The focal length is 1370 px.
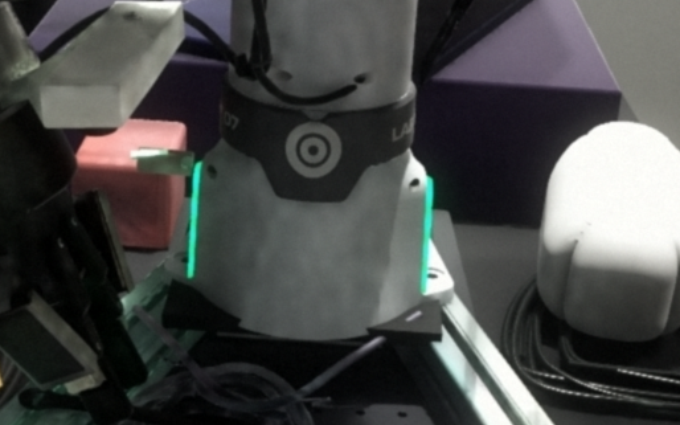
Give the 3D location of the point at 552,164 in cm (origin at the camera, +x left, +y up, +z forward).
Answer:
(-16.9, 3.8, 109.2)

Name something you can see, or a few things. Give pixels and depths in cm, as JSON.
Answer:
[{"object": "white case", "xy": [647, 195], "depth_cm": 92.8}, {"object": "grey cable coil", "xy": [270, 417], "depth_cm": 76.7}]

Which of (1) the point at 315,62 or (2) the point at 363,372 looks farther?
(2) the point at 363,372

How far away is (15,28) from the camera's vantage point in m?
0.652

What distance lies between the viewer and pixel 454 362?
810 millimetres

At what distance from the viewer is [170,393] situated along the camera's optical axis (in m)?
0.790

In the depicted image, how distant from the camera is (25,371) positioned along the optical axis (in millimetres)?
671

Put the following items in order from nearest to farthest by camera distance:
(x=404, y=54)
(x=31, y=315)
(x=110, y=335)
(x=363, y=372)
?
(x=31, y=315), (x=110, y=335), (x=404, y=54), (x=363, y=372)

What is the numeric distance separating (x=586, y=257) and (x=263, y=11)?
340mm

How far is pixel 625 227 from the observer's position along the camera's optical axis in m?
0.900

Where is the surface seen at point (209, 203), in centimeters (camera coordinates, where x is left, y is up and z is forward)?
(8.0, 0.6, 83.5)

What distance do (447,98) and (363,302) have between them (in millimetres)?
294

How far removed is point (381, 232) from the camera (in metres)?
0.822

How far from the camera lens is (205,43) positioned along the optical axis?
1067 mm

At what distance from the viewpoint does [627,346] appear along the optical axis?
0.946 m

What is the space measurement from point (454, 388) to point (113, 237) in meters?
0.214

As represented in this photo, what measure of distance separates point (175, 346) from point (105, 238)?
0.084m

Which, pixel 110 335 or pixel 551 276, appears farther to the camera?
pixel 551 276
